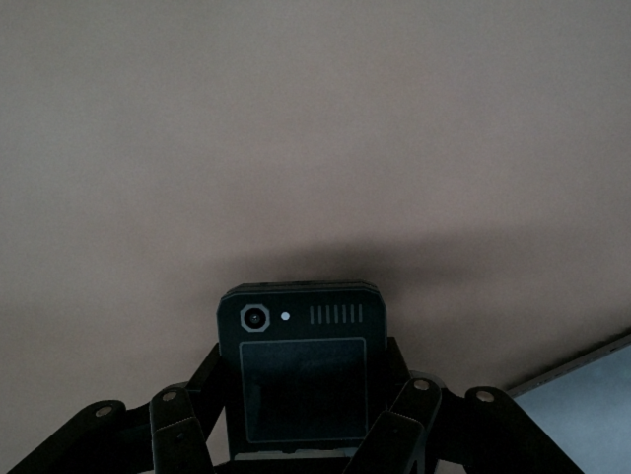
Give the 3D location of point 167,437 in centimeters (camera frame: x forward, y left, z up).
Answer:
(8.4, 3.8, -5.2)

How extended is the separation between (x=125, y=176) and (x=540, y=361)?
257mm

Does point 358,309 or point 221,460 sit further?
point 221,460

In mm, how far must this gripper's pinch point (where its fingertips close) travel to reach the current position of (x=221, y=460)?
110

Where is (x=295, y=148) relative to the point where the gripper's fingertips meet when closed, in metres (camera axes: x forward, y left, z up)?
(0.008, 0.007, 0.104)

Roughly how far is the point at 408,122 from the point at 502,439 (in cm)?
13.8

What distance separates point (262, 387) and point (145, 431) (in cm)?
4.8

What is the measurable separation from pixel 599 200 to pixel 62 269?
0.982 ft

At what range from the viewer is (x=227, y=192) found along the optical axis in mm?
175

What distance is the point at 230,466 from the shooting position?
0.08 m

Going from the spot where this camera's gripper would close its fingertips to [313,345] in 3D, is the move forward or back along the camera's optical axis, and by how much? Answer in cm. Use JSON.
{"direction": "back", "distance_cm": 2.6}

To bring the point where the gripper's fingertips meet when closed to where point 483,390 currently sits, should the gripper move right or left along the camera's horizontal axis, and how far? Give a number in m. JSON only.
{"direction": "right", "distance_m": 0.058}

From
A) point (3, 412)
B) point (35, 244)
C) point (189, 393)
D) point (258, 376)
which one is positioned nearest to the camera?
point (189, 393)

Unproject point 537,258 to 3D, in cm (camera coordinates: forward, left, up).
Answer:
(17.1, -12.3, -1.2)

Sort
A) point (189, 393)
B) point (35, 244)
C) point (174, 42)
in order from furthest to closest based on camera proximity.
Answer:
point (35, 244)
point (174, 42)
point (189, 393)

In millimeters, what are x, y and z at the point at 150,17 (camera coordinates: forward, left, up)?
(162, 82, 109)

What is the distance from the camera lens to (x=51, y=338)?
0.643ft

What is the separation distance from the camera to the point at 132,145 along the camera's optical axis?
0.569ft

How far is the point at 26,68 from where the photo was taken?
6.68 inches

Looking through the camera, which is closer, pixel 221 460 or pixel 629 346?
pixel 629 346

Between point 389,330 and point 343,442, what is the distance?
0.06 meters

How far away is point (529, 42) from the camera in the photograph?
0.504 feet

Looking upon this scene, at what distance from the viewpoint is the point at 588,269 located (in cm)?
17.1

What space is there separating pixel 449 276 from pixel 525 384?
0.07 meters

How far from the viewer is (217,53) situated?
16.3 cm

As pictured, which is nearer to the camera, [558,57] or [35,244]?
[558,57]

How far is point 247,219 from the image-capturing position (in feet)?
0.58
